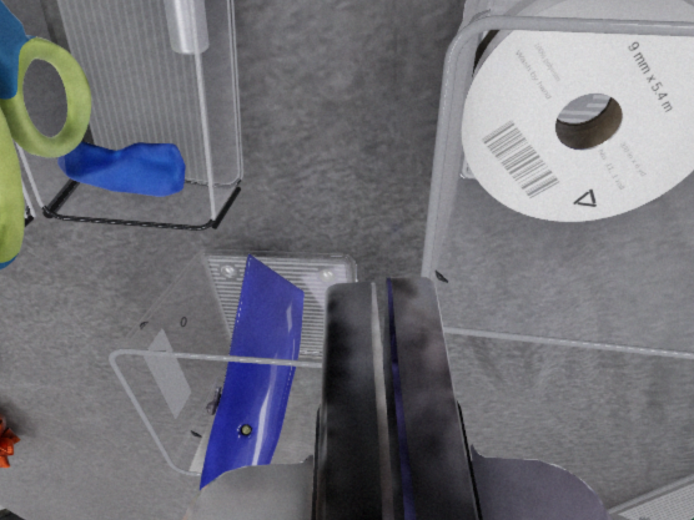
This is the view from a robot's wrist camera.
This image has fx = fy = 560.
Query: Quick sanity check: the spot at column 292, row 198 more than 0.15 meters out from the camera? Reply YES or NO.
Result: YES
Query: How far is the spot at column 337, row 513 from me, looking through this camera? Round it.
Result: 0.05 meters
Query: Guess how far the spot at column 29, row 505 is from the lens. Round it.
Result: 0.57 meters
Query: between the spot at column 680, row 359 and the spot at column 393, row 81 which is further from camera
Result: the spot at column 680, row 359
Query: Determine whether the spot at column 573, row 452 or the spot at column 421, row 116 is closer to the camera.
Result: the spot at column 421, row 116
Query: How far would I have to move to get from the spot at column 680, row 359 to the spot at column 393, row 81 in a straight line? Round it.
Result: 0.21 meters
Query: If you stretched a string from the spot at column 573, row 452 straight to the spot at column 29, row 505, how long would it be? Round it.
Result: 0.53 meters
